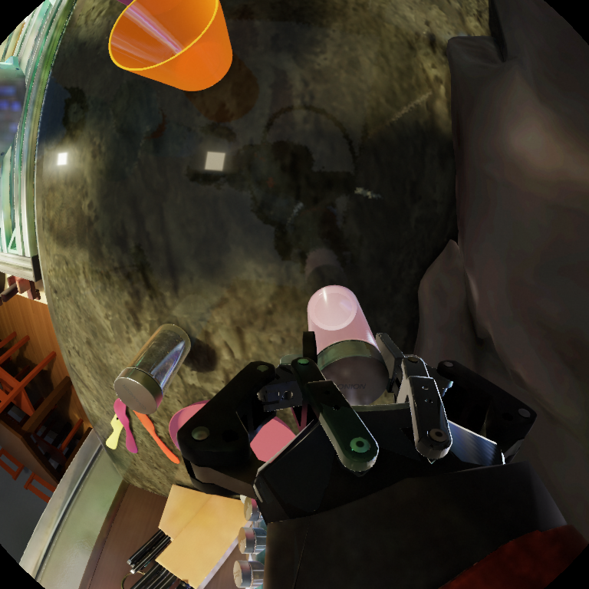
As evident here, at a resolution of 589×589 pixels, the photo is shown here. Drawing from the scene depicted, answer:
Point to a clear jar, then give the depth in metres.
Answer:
(333, 324), 0.157 metres

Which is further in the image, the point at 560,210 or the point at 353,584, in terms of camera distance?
the point at 560,210

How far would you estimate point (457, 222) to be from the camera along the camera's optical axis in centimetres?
20.9

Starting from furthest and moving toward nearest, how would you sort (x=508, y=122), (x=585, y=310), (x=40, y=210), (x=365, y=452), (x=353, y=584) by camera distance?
(x=40, y=210)
(x=508, y=122)
(x=585, y=310)
(x=365, y=452)
(x=353, y=584)

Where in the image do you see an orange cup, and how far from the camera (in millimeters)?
(164, 37), 122 millimeters

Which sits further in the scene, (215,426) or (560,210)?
(560,210)

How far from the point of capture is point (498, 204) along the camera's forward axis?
16.7 cm

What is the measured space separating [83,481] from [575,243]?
3.305ft

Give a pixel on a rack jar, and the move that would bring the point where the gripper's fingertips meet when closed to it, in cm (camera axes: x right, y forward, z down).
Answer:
(253, 536), offset (-8.7, 8.5, 29.6)

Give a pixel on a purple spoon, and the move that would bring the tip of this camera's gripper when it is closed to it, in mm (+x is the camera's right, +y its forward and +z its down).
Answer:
(125, 421), offset (-297, 158, 166)

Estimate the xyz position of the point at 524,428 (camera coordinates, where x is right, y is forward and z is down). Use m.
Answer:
(0.089, 0.066, 0.052)

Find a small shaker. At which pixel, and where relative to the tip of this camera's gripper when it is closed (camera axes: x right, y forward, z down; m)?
[170, 338], offset (-0.152, 0.070, 0.009)

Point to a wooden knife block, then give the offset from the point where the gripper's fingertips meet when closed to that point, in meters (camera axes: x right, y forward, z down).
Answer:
(200, 553), offset (-0.197, 0.121, 0.424)

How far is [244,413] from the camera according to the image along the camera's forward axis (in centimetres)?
9.3

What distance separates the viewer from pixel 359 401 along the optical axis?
0.466 ft

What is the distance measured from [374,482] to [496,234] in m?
0.22

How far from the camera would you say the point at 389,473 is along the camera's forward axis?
0.06m

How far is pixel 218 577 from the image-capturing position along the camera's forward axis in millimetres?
311

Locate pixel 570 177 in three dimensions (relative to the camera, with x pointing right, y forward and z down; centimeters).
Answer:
(22.9, 11.8, -9.7)

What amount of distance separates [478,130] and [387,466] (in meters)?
0.23

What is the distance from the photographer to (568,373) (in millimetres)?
127

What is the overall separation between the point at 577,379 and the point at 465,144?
21.5cm

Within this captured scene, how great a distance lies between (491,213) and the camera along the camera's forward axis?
171mm
